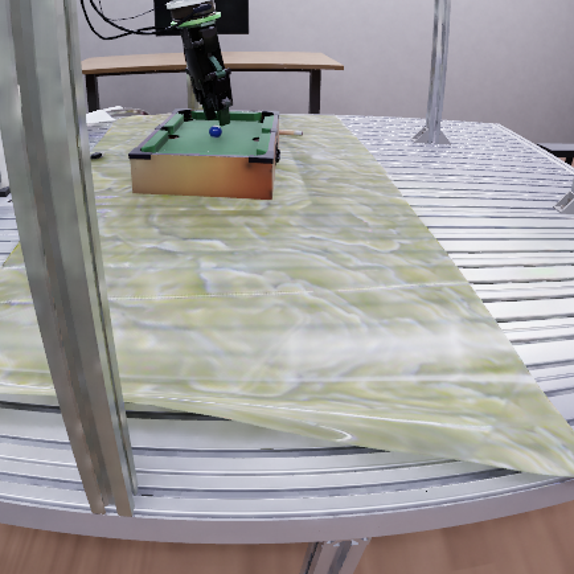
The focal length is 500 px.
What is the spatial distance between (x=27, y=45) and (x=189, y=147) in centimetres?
72.0

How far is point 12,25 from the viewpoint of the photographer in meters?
0.149

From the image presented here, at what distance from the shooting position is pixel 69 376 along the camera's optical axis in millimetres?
239

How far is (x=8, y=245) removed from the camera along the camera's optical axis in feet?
2.046

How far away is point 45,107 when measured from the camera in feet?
0.546

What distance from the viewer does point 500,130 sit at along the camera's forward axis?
1.359 m

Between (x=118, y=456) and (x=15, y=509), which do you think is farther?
(x=15, y=509)

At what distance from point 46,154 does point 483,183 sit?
0.921 m

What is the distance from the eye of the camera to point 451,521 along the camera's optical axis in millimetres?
360

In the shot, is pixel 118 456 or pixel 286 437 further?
pixel 286 437

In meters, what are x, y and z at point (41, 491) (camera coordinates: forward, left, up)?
(0.315, 0.171, -0.154)

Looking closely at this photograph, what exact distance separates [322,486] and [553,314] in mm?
377

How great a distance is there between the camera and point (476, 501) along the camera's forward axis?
1.143ft

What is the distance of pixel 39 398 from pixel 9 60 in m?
0.323

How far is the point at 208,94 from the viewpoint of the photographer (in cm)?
83.5

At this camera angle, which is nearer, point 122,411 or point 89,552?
point 122,411

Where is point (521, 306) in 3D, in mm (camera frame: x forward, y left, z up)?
(569, -287, -27)
